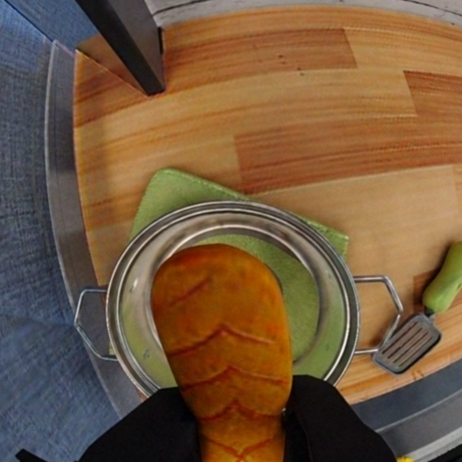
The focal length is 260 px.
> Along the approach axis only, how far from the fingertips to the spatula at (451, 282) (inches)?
2.0
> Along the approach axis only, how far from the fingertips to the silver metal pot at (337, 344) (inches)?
1.4
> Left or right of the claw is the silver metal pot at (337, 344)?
right
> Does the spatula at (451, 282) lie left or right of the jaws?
right
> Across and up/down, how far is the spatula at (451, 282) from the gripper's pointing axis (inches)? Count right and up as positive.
4.4, 1.1
